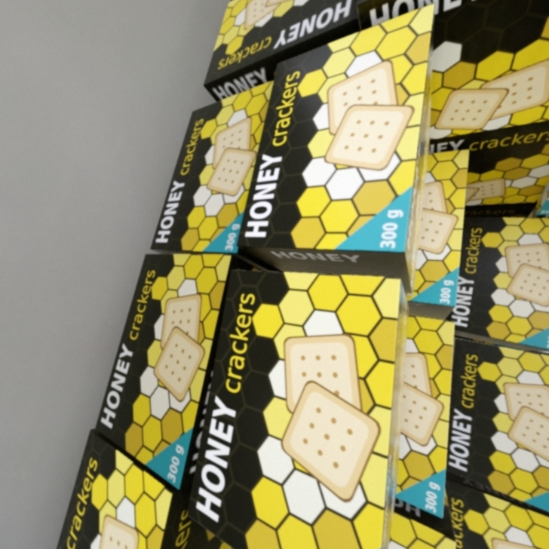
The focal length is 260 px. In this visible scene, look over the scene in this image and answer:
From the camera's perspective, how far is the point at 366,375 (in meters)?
0.116

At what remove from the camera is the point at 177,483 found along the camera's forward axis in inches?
5.83

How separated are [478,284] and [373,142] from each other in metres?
0.261

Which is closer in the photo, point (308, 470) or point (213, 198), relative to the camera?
point (308, 470)

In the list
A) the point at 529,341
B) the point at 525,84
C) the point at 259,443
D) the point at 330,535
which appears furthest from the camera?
the point at 529,341

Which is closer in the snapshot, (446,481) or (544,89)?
(544,89)

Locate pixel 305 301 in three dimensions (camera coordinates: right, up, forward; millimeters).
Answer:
(16, -15, 138)

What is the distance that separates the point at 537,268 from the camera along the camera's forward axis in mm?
280

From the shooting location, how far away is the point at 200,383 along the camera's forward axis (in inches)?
6.27

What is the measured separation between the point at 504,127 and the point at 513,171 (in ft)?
0.217

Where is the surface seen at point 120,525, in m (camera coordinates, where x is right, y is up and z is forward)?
(-0.097, -0.157, 0.160)

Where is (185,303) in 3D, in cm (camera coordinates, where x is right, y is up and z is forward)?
(-6.4, -2.1, 18.5)

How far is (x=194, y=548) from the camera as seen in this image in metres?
0.163

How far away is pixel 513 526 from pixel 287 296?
0.343 metres

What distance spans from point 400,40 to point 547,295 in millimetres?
294

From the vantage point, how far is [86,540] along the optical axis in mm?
171

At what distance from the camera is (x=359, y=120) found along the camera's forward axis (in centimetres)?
14.7

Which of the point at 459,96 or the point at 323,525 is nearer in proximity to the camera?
the point at 323,525

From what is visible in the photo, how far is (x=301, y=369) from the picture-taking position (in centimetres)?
13.1

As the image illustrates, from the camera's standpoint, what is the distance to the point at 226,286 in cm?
17.3

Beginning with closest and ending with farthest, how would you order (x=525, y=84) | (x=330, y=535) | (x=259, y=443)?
(x=330, y=535)
(x=259, y=443)
(x=525, y=84)

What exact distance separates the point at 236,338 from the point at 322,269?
78 millimetres

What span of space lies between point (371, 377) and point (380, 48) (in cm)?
18.2
